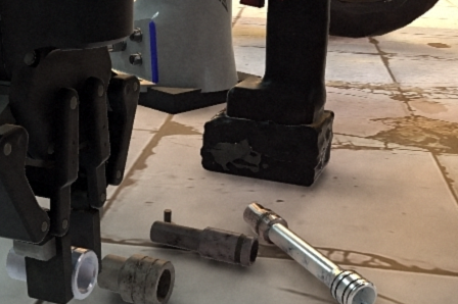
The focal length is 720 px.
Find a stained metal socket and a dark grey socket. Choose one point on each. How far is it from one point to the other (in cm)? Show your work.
Stained metal socket: pixel (134, 287), depth: about 44.0 cm
Dark grey socket: pixel (215, 244), depth: about 50.7 cm
Offset across the image: about 5.7 cm
Depth offset = 50.7 - 44.0 = 6.7 cm
Total distance = sqrt(offset across the image^2 + depth offset^2) = sqrt(5.7^2 + 6.7^2) = 8.8 cm
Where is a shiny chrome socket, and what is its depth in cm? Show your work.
Location: (81, 275)
Opposite edges: (84, 248), (84, 297)
Size in pixels = 297 - 248 = 49 px
True size: about 2.6 cm
Depth = focal length * true size / size in pixels = 720 * 2.6 / 49 = 38.2 cm
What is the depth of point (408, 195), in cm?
65.8
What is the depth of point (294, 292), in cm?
48.1
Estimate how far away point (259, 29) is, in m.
1.57
